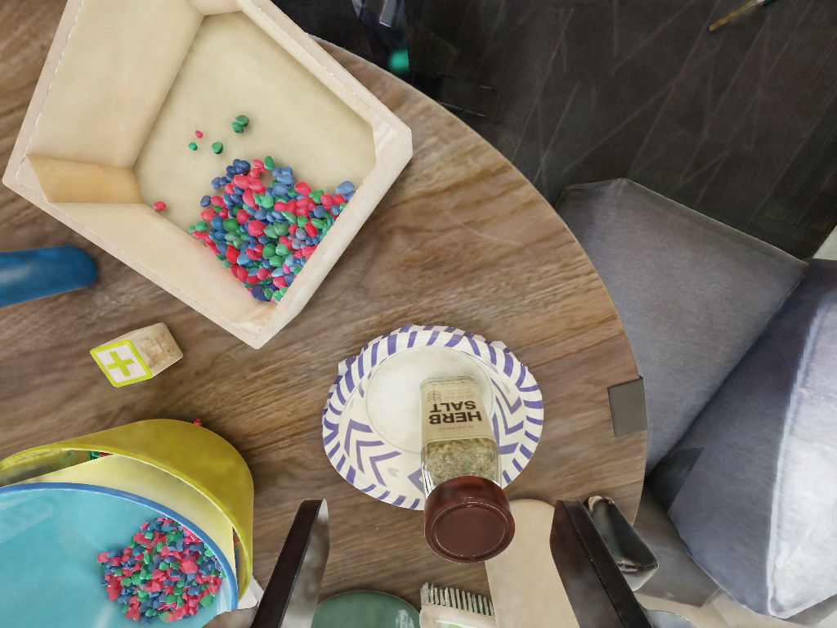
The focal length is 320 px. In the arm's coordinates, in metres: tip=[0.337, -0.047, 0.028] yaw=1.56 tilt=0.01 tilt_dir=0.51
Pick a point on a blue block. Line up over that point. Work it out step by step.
Blue block: at (29, 266)
Where the gripper would land: (427, 344)
Gap right in the picture ≈ -0.229 m
Gap up in the picture ≈ 0.059 m
Picture right, in the arm's axes = (cos(yaw), sin(yaw)) = (cos(1.56), sin(1.56)) = (0.011, 1.000)
Picture up, in the arm's axes = (-sin(yaw), cos(yaw)) = (-1.000, 0.011)
Move = gap right × picture right + gap up × picture up = -0.229 × (0.011, 1.000) + 0.059 × (-1.000, 0.011) = (-0.062, -0.228) m
Goal = tip + move = (0.337, -0.047) + (-0.062, -0.228) = (0.275, -0.275) m
Length of the move = √((-0.062)² + (-0.228)²) = 0.236 m
Already lined up (within 0.02 m)? 0.236 ≥ 0.02, so no
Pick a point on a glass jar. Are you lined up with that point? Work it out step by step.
Glass jar: at (453, 410)
Where the gripper would land: (427, 344)
Gap right in the picture ≈ 0.015 m
Gap up in the picture ≈ -0.029 m
Picture right, in the arm's axes = (cos(yaw), sin(yaw)) = (cos(1.56), sin(1.56)) = (0.011, 1.000)
Picture up, in the arm's axes = (-sin(yaw), cos(yaw)) = (-1.000, 0.011)
Move = gap right × picture right + gap up × picture up = 0.015 × (0.011, 1.000) + (-0.029) × (-1.000, 0.011) = (0.029, 0.015) m
Goal = tip + move = (0.337, -0.047) + (0.029, 0.015) = (0.366, -0.032) m
Length of the move = √(0.029² + 0.015²) = 0.033 m
Lined up (within 0.02 m)? 0.033 ≥ 0.02, so no
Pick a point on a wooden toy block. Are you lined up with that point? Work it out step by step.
Wooden toy block: at (140, 347)
Where the gripper would land: (427, 344)
Gap right in the picture ≈ -0.189 m
Gap up in the picture ≈ 0.004 m
Picture right, in the arm's axes = (cos(yaw), sin(yaw)) = (cos(1.56), sin(1.56)) = (0.011, 1.000)
Picture up, in the arm's axes = (-sin(yaw), cos(yaw)) = (-1.000, 0.011)
Move = gap right × picture right + gap up × picture up = -0.189 × (0.011, 1.000) + 0.004 × (-1.000, 0.011) = (-0.006, -0.189) m
Goal = tip + move = (0.337, -0.047) + (-0.006, -0.189) = (0.331, -0.236) m
Length of the move = √((-0.006)² + (-0.189)²) = 0.189 m
Lined up (within 0.02 m)? 0.189 ≥ 0.02, so no
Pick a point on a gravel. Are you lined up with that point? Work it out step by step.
Gravel: at (174, 585)
Where the gripper would land: (427, 344)
Gap right in the picture ≈ -0.189 m
Gap up in the picture ≈ -0.177 m
Picture right, in the arm's axes = (cos(yaw), sin(yaw)) = (cos(1.56), sin(1.56)) = (0.011, 1.000)
Picture up, in the arm's axes = (-sin(yaw), cos(yaw)) = (-1.000, 0.011)
Move = gap right × picture right + gap up × picture up = -0.189 × (0.011, 1.000) + (-0.177) × (-1.000, 0.011) = (0.175, -0.191) m
Goal = tip + move = (0.337, -0.047) + (0.175, -0.191) = (0.512, -0.238) m
Length of the move = √(0.175² + (-0.191)²) = 0.259 m
Lined up (within 0.02 m)? 0.259 ≥ 0.02, so no
